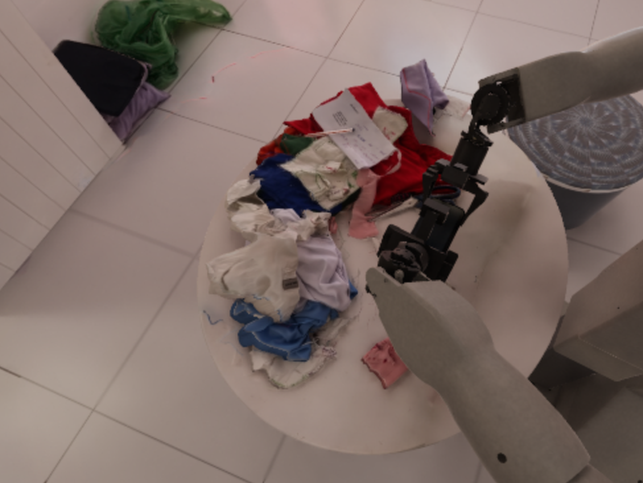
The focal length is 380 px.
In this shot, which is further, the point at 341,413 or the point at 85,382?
the point at 85,382

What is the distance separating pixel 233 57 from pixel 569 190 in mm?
1855

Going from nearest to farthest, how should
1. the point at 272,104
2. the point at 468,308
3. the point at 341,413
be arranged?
the point at 468,308 → the point at 341,413 → the point at 272,104

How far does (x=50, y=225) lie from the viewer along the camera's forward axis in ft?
5.975

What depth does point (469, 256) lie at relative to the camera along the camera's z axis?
2.806ft

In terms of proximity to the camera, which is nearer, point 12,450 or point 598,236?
point 12,450

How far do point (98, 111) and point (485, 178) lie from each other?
184.4cm

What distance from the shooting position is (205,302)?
864mm

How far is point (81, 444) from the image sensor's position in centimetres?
134.8

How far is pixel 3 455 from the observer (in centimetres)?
135.8

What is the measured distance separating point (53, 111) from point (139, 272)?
0.691 metres

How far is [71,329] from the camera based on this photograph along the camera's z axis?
1.574 meters

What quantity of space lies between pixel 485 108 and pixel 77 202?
1.820 m

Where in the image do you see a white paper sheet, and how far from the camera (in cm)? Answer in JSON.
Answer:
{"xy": [329, 114], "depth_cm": 101.3}

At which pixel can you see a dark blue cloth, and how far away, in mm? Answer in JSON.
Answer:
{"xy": [291, 195], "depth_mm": 881}

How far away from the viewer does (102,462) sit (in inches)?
51.52

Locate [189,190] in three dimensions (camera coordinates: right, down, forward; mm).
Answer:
(-573, -208, 1868)

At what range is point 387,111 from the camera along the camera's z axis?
983 mm

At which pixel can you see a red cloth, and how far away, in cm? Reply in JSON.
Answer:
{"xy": [413, 160], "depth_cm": 97.7}

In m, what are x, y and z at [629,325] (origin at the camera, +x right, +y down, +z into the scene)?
(0.531, 0.144, 0.582)
